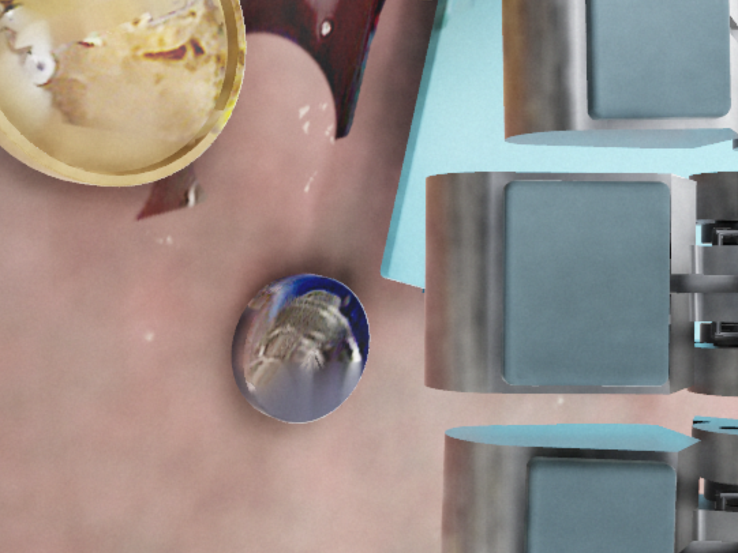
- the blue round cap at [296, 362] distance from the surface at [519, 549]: 10.8 cm
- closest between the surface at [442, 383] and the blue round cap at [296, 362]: The surface at [442, 383]
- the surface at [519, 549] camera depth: 9.8 cm
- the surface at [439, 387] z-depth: 10.5 cm
